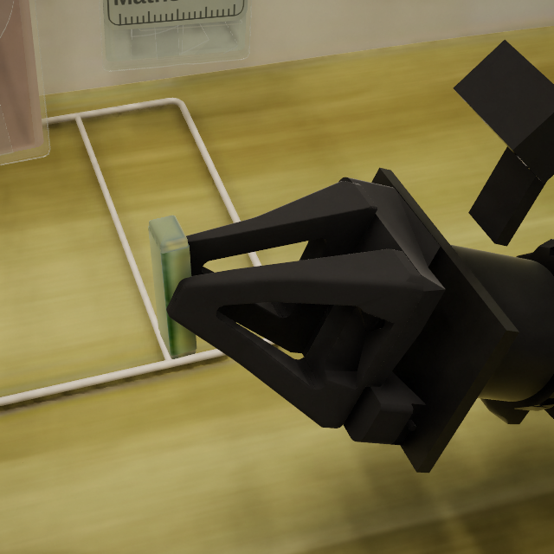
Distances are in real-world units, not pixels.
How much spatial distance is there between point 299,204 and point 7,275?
25.8 centimetres

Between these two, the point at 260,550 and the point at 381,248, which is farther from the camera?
the point at 260,550

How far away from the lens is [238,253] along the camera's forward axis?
409mm

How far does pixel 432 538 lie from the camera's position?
1.734ft

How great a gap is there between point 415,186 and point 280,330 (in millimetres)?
279

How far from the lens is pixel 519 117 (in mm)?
390

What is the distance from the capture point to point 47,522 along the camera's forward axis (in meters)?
0.523

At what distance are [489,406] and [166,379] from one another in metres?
0.171

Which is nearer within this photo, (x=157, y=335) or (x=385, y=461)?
(x=385, y=461)

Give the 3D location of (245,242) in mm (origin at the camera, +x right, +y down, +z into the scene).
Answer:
(-11, -12, 408)

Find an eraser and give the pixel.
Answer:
(173, 253)

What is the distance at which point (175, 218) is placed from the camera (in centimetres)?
38.6

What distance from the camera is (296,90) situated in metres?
0.760

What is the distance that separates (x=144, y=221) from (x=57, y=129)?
0.098 metres

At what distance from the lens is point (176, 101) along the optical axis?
2.420 ft

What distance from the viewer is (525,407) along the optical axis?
1.539ft

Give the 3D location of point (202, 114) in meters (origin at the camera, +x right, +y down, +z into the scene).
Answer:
(-0.046, -0.100, 0.737)

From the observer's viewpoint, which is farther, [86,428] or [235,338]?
[86,428]
